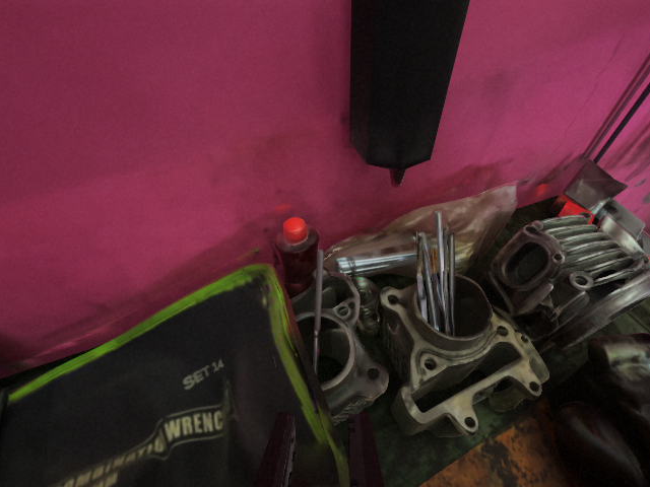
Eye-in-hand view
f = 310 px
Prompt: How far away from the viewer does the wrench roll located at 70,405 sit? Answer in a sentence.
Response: The estimated depth of the wrench roll located at 70,405 from the camera is 274 mm.

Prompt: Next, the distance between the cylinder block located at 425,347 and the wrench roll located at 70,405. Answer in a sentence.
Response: Measured point to point, the cylinder block located at 425,347 and the wrench roll located at 70,405 are 300 mm apart.

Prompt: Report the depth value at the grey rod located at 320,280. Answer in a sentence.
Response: Judging by eye, the grey rod located at 320,280 is 230 mm from the camera.

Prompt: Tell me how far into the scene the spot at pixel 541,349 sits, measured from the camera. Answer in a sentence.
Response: From where the picture was taken, the spot at pixel 541,349 is about 288 mm away.

